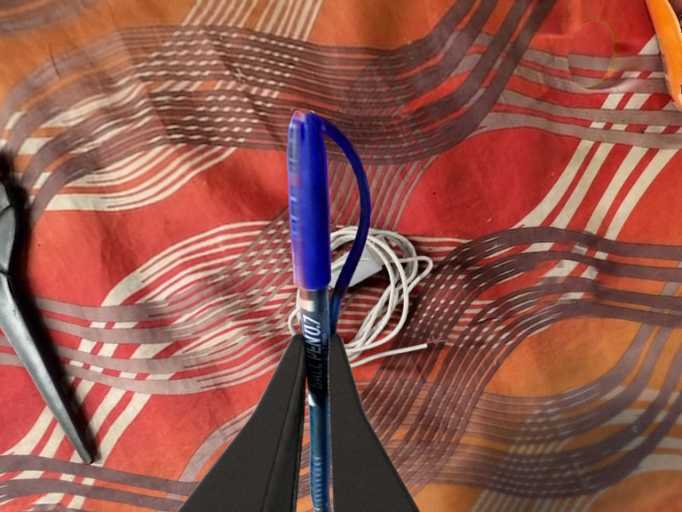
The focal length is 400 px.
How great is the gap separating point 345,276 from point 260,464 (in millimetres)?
49

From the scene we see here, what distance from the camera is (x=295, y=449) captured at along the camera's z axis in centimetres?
10.7

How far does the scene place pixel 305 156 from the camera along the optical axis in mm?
93

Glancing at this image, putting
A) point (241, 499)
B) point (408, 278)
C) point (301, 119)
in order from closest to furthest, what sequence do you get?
point (241, 499)
point (301, 119)
point (408, 278)

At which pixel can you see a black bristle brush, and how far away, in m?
[23,334], 0.217 m

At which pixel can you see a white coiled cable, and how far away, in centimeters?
[370,264], 20.0 centimeters

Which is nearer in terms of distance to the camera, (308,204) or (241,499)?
(241,499)

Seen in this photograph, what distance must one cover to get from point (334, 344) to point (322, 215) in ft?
0.122

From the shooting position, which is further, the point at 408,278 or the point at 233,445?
the point at 408,278

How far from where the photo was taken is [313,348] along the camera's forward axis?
116 mm

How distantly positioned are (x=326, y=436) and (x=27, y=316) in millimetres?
193

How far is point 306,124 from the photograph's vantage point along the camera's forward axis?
0.092 meters

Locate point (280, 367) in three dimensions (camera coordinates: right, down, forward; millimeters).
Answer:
(-16, 29, 102)

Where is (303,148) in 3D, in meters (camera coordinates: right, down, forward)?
(-0.009, -0.025, 0.093)

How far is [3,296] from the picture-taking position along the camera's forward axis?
0.705 ft

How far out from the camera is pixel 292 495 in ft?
0.336

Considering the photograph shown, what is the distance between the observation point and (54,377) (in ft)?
0.729

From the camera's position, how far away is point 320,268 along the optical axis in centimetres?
10.5

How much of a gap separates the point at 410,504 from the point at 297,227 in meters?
0.064
